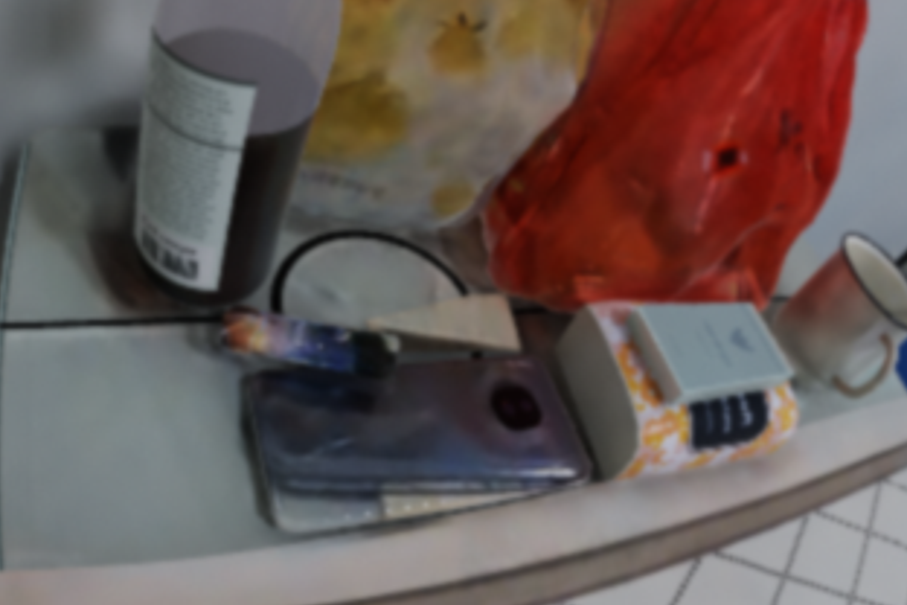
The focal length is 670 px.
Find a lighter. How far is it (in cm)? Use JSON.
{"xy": [367, 362], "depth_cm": 30.2}
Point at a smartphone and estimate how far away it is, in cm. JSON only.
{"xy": [417, 426], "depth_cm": 30.4}
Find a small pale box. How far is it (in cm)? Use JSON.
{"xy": [681, 370], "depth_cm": 32.5}
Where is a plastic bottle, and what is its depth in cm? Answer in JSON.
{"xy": [225, 149], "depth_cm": 23.4}
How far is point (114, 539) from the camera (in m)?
0.223
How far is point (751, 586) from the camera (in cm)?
33.1
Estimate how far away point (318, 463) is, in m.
0.270
